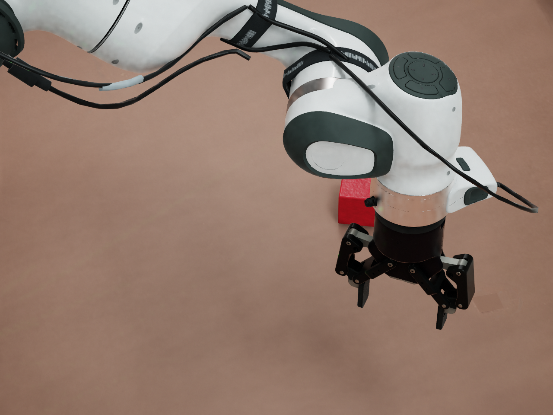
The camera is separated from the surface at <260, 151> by 3.00 meters.
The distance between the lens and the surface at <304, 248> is 2.87 meters.
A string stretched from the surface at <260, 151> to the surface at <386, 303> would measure 0.32 meters.
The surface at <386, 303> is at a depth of 2.80 meters.
